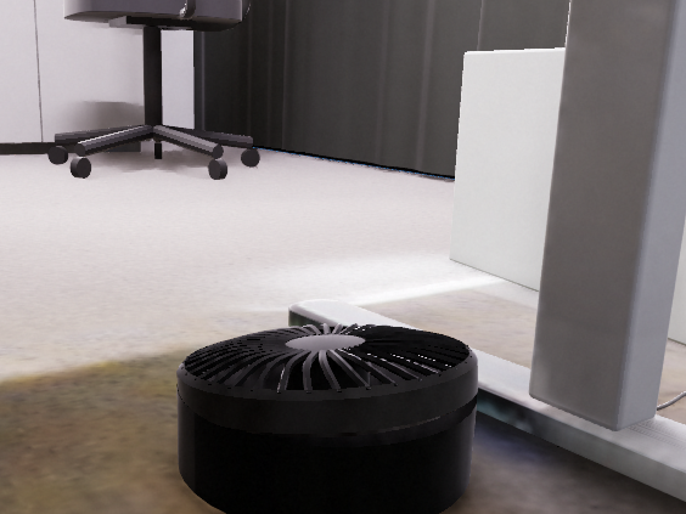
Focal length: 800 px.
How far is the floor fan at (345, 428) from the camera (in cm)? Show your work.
Real span ≈ 19.2 cm
Edge pixels: (177, 428), (474, 428)
Span in the image = 474 - 177 = 297 px
Depth = focal length · real span / span in the image = 800 · 19.2 / 297 = 51.7 cm
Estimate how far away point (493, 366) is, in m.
0.68
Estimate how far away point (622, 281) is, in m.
0.53
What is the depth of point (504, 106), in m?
1.10
